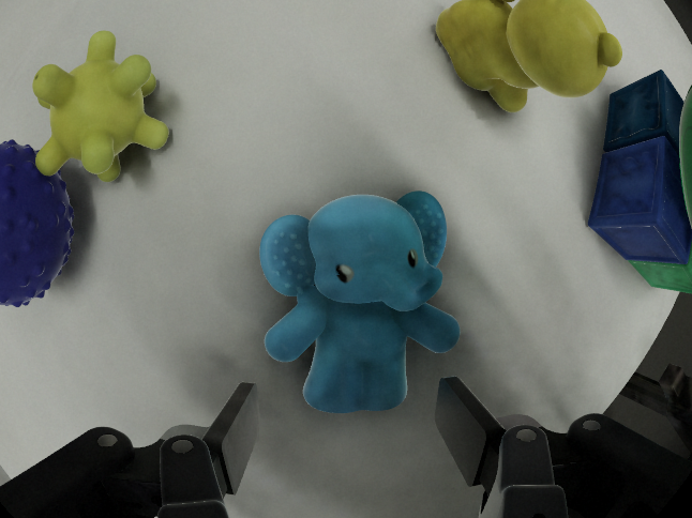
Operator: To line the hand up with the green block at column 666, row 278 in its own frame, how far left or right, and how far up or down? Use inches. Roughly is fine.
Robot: right by 9, then up by 1
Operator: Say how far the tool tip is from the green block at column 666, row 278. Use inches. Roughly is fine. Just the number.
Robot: 9
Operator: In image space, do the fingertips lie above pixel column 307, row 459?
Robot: yes
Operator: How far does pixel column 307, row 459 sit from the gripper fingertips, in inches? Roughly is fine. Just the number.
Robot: 3
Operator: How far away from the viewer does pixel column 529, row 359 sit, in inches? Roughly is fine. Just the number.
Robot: 5
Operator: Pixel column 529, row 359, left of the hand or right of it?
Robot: right
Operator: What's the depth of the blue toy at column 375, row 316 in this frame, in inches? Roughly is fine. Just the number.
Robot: 4
